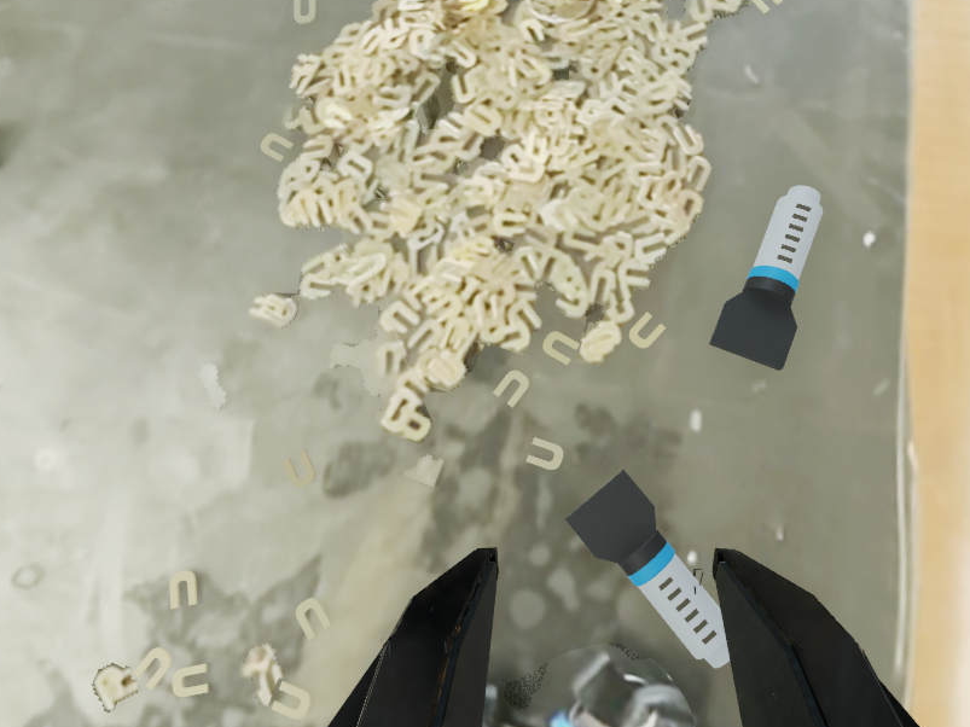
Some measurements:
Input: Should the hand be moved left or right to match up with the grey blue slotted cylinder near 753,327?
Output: right
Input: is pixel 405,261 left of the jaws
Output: yes
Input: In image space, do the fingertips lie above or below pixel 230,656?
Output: above
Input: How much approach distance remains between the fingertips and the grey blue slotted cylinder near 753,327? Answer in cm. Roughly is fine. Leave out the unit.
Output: 9
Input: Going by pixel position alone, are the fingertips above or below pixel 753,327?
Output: below
